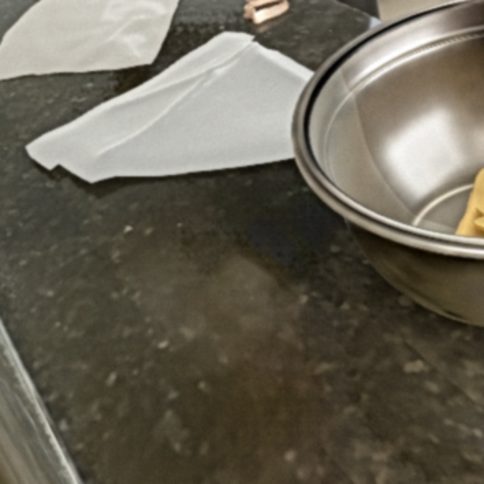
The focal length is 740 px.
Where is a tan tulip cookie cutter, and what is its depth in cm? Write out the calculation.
Position in the image: (264, 14)
Edge pixels: (244, 13), (286, 0)
Apparent size = √((286 - 244)² + (13 - 0)²) = 44 px
True size ≈ 5.0 cm
Distance from the camera = focal length × true size / apparent size = 740 × 5.0 / 44 = 84.1 cm
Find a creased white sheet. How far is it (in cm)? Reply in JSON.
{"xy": [226, 90], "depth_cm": 73.0}
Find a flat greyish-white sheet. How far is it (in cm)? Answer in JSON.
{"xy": [60, 32], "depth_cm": 94.7}
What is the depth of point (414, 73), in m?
0.533
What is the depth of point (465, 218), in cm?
51.1
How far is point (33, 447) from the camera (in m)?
0.376
